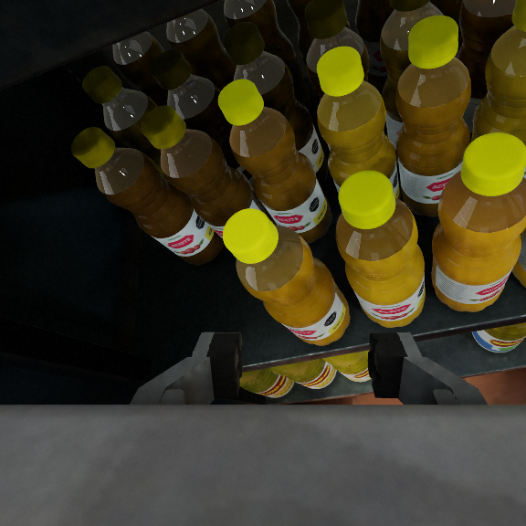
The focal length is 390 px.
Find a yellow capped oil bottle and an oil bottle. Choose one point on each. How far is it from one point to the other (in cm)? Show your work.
Yellow capped oil bottle: at (382, 253), depth ≈ 24.3 cm
Oil bottle: at (291, 191), depth ≈ 35.9 cm
Difference in the image plane ≈ 8.4 cm
Depth difference = 35.9 − 24.3 = 11.6 cm
Straight-line distance = √(difference in the image plane² + depth difference²) = √(8.4² + 11.6²) = 14.3 cm
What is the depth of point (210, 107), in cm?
35.8
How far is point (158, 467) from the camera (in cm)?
8.0
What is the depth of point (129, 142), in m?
0.39
